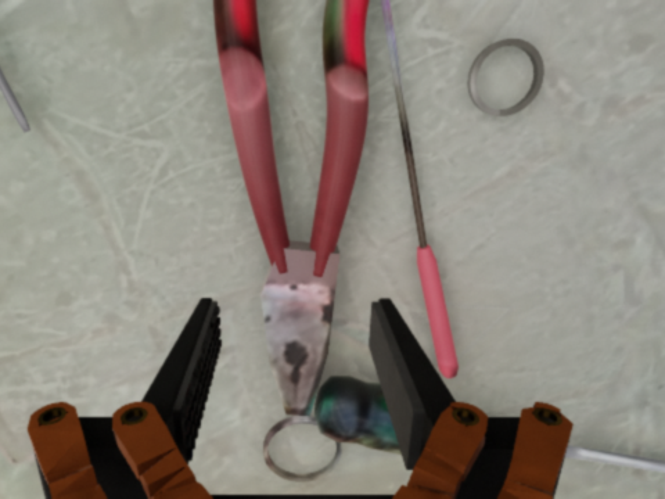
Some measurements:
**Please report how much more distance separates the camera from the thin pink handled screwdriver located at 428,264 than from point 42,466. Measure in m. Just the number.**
0.125

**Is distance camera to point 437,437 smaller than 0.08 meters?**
No.

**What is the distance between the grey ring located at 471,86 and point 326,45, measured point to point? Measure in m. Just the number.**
0.063

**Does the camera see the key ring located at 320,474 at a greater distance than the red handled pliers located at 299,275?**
Yes.

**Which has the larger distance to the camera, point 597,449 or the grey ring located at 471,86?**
point 597,449

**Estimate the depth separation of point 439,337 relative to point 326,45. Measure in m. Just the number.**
0.052

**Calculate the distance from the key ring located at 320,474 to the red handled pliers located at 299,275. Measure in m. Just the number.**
0.128

